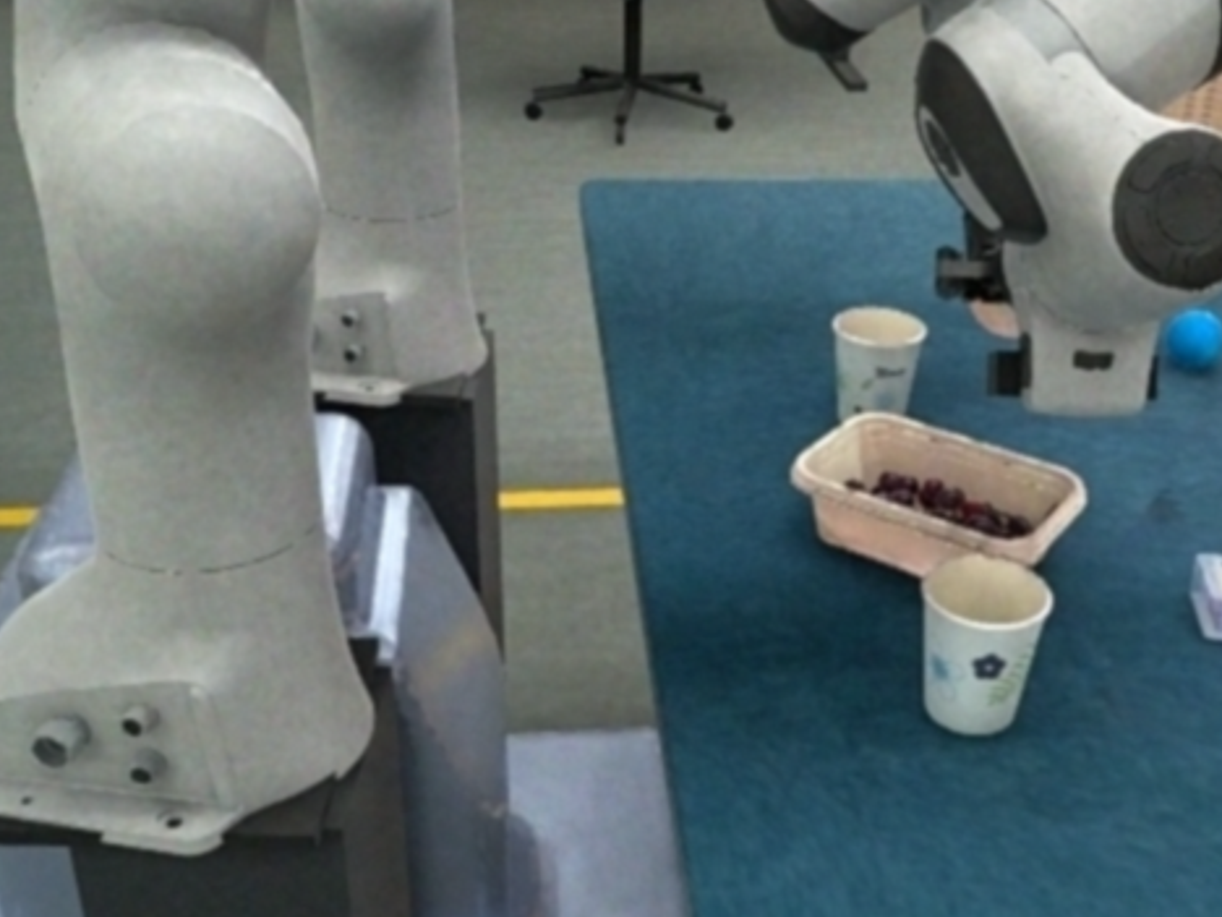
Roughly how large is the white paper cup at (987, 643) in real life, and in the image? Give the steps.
Physical span ≈ 10.2 cm
Edges: (987, 556), (987, 733)
Span in pixels = 733 - 556 = 177 px
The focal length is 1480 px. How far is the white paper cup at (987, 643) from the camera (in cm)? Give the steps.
Distance from the camera = focal length × physical span / span in pixels = 1480 × 10.2 / 177 = 85.3 cm
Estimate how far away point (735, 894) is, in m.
0.734
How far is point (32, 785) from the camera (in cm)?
76.1
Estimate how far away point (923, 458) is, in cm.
107.0
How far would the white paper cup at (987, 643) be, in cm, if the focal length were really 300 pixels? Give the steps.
Distance from the camera = focal length × physical span / span in pixels = 300 × 10.2 / 177 = 17.3 cm
